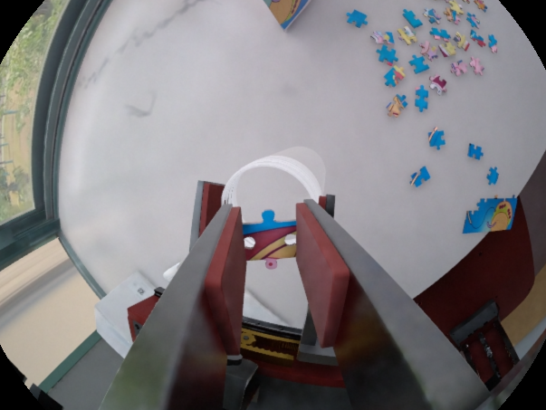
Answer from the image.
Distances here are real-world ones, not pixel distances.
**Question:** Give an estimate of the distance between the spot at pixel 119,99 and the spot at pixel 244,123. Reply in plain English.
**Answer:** Estimated: 9 inches.

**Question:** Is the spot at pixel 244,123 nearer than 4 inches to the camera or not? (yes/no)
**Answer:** No

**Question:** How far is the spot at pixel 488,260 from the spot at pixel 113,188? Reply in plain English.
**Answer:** It's about 33 inches.

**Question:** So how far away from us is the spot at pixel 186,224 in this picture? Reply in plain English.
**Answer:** Estimated at 11 inches.

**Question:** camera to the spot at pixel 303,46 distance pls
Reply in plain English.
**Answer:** I'd estimate 7 inches.

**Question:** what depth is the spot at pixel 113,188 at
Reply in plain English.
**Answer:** 12 inches.

